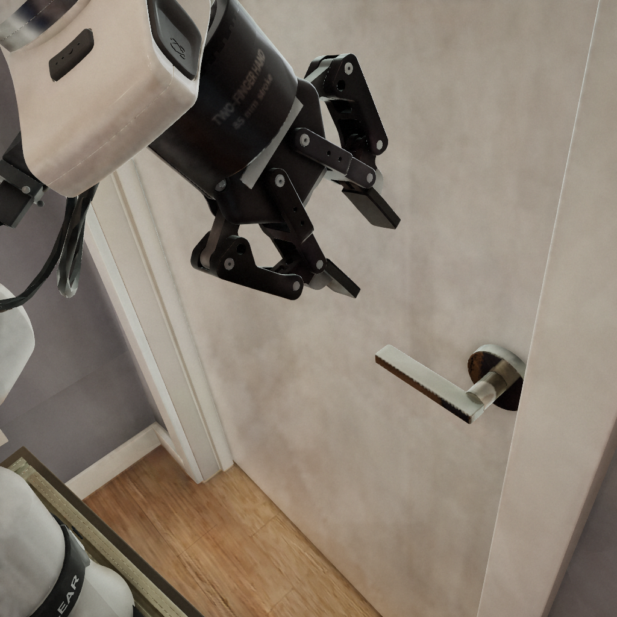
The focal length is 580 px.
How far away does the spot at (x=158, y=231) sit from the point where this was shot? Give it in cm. The depth is 111.5 cm.
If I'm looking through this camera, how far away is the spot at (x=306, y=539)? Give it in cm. 144.2 cm or so.
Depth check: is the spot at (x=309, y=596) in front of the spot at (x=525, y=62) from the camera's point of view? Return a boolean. False
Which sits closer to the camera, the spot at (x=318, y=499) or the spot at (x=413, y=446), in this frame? The spot at (x=413, y=446).
